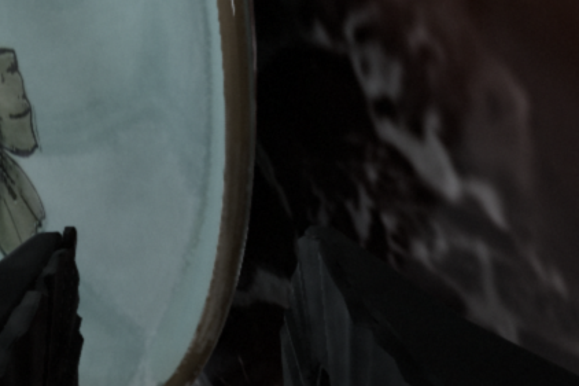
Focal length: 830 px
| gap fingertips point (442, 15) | 48 mm |
